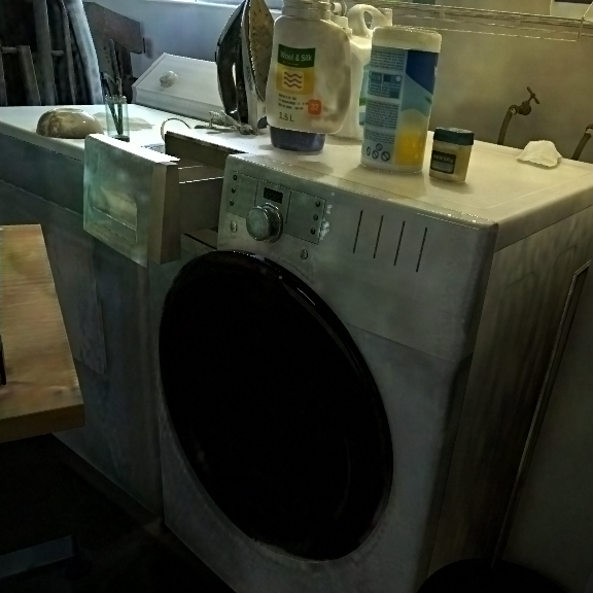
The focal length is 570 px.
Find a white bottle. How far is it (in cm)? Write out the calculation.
Location: (321, 64)
Edge pixels: (268, 70), (351, 80)
Apparent size = sqrt((351 - 268)^2 + (80 - 70)^2) = 84 px
Actual size: about 12.8 cm
Distance = focal length * actual size / apparent size = 570 * 12.8 / 84 = 86.9 cm
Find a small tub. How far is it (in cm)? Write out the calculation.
Location: (451, 168)
Edge pixels: (430, 159), (468, 165)
Apparent size = sqrt((468 - 430)^2 + (165 - 159)^2) = 38 px
Actual size: about 6.1 cm
Distance = focal length * actual size / apparent size = 570 * 6.1 / 38 = 91.5 cm
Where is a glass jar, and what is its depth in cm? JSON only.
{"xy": [117, 111], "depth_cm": 123.8}
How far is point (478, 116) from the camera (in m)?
1.64
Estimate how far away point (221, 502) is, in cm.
112.0
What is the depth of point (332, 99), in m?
0.87
